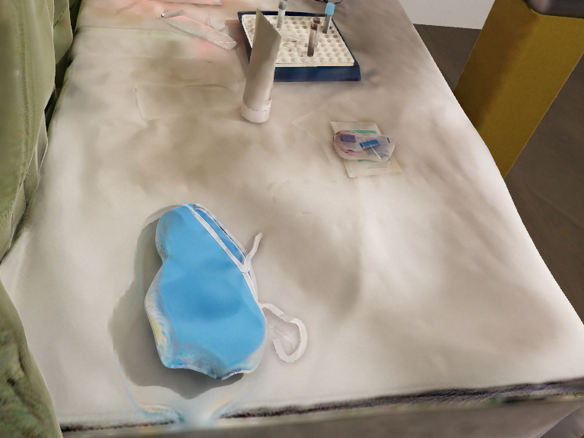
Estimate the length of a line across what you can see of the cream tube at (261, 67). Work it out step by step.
Real size ≈ 12.0 cm
Edges: (255, 110), (269, 22)
Size in pixels = sqrt((269 - 255)^2 + (110 - 22)^2) = 89 px
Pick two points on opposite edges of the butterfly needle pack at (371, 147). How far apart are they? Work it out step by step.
Real size ≈ 8.9 cm
Edges: (333, 142), (393, 150)
Size in pixels = sqrt((393 - 333)^2 + (150 - 142)^2) = 61 px
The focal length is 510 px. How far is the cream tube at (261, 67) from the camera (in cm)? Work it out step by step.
Depth = focal length * real size / size in pixels = 510 * 12.0 / 89 = 68.8 cm
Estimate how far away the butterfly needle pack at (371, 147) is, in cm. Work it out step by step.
Depth = focal length * real size / size in pixels = 510 * 8.9 / 61 = 74.4 cm
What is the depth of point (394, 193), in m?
0.68
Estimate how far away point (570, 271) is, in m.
1.57
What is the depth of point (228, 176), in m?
0.66
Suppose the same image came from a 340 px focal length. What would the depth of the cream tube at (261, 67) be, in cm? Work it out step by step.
Depth = focal length * real size / size in pixels = 340 * 12.0 / 89 = 45.8 cm
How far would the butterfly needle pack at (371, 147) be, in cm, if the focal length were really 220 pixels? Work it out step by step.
Depth = focal length * real size / size in pixels = 220 * 8.9 / 61 = 32.1 cm
